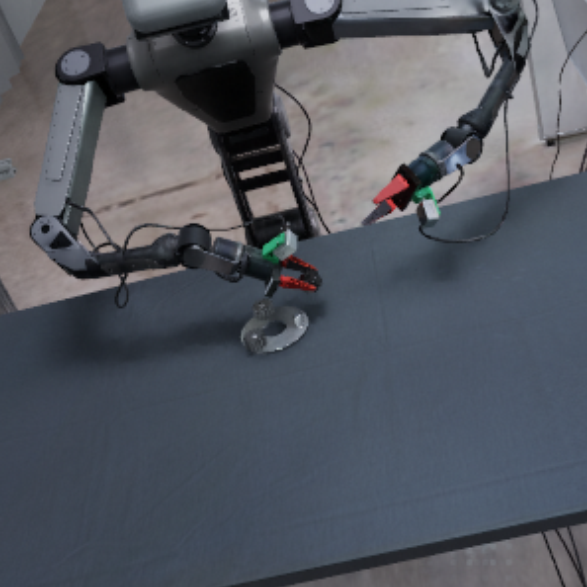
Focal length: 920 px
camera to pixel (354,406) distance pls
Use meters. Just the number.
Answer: 1.59
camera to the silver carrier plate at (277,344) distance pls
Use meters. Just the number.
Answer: 1.78
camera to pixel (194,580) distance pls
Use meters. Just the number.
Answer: 1.39
